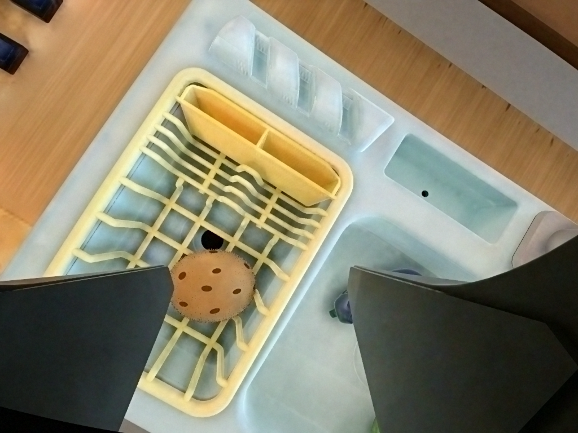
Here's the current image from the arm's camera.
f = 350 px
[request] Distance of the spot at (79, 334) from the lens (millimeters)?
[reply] 72 millimeters
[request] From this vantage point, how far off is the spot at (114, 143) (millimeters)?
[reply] 214 millimeters
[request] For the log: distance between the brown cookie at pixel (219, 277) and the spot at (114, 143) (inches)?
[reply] 4.2 inches
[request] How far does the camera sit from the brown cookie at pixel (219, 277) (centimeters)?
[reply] 23.4 centimeters
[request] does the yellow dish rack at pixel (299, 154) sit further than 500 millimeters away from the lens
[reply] no
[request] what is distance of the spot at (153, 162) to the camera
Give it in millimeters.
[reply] 237 millimeters
